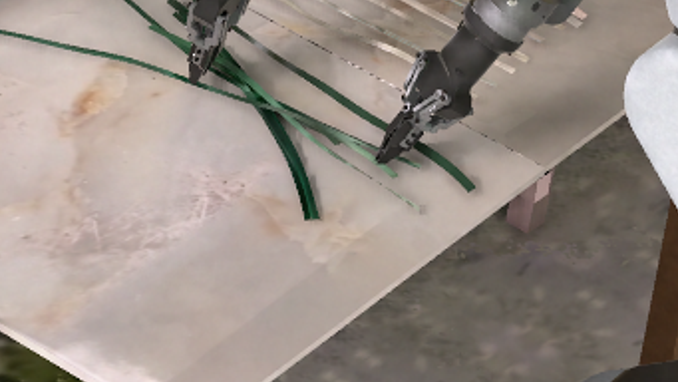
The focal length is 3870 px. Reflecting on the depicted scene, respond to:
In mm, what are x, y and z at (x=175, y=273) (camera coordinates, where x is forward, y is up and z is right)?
(3790, -81, -160)

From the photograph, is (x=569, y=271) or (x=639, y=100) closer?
(x=639, y=100)

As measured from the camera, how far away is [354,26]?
4167 mm

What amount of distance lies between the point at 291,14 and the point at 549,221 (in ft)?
3.065

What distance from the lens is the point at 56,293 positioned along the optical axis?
147.46 inches

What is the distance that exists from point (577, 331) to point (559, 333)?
0.024 m

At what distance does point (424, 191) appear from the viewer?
12.926 feet

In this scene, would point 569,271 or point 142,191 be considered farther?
point 569,271

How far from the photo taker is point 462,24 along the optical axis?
390.5cm

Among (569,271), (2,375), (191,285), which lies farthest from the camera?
(569,271)

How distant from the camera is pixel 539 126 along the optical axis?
4.053m

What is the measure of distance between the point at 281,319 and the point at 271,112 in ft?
1.092

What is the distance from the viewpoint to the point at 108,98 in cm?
401.4

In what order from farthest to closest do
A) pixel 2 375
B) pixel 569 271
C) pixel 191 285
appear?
pixel 569 271, pixel 2 375, pixel 191 285

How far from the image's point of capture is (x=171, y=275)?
3.787 m

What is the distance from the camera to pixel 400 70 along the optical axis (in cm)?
410.9

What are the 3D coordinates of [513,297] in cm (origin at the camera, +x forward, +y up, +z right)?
(487.6, -13.4, 22.1)

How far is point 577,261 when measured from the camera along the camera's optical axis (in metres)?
4.956

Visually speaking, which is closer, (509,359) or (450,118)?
(450,118)

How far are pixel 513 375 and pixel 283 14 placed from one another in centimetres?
76.4

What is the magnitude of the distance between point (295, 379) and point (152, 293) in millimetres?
939

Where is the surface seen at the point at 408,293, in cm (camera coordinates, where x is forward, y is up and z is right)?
(485.1, -12.9, 8.7)

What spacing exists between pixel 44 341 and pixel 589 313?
1.328 m
